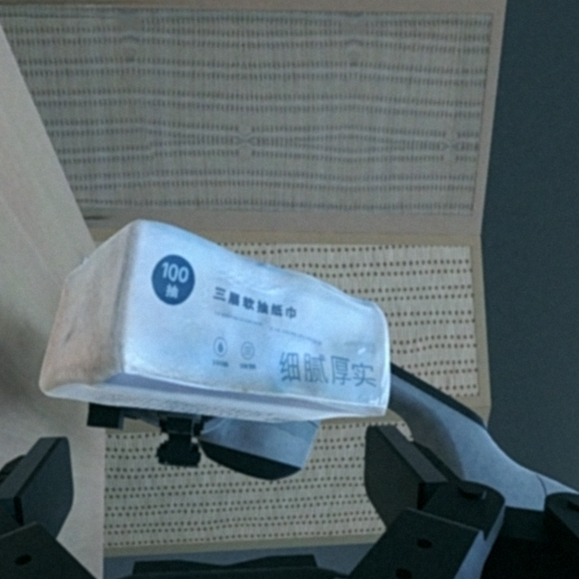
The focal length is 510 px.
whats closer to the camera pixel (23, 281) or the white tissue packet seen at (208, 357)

the white tissue packet seen at (208, 357)

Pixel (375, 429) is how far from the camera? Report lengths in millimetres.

140 mm

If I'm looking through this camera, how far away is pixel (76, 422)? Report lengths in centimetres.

69.8 cm

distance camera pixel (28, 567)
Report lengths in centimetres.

6.6 cm

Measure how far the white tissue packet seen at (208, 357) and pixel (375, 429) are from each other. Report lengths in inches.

3.1 in

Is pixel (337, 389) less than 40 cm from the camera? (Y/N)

Y

